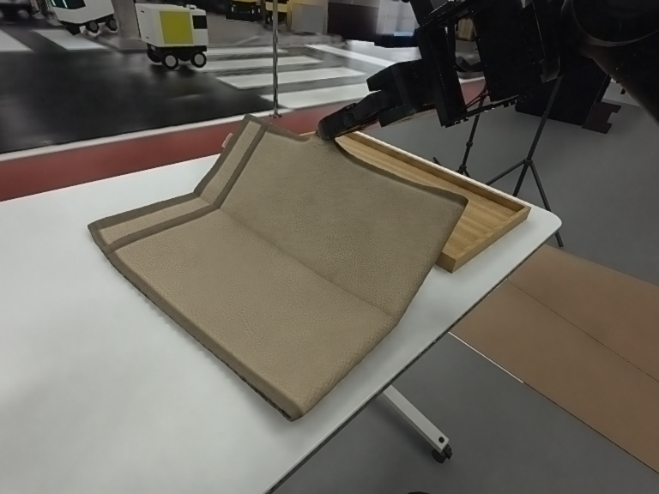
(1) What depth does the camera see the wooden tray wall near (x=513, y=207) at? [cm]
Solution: 69.2
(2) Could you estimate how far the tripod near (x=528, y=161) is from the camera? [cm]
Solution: 212.2
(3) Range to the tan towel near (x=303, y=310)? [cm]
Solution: 44.3
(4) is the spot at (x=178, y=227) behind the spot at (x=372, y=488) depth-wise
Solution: no
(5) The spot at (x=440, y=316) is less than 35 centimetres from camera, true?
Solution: no
